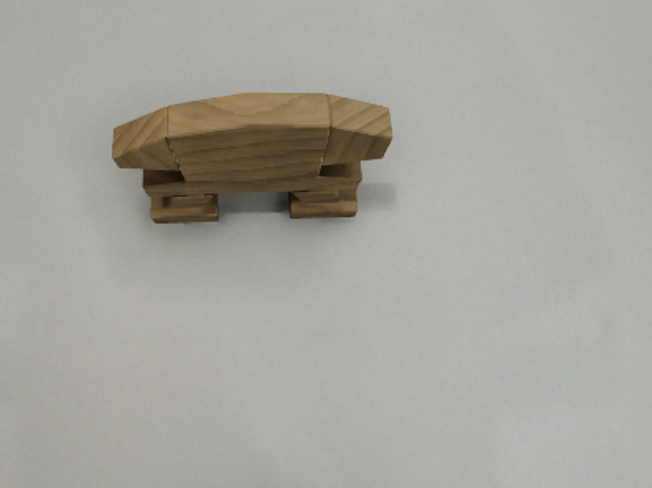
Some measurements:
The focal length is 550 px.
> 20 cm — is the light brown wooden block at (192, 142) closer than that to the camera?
yes
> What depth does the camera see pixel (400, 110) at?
around 13.4 cm
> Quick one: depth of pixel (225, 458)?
around 11.1 cm
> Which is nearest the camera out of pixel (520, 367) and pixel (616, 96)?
pixel (520, 367)
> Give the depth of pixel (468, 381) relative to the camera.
around 12.0 cm
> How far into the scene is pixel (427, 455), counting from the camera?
around 11.5 cm
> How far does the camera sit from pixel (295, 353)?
around 11.8 cm
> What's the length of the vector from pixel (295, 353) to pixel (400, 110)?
around 6.5 cm
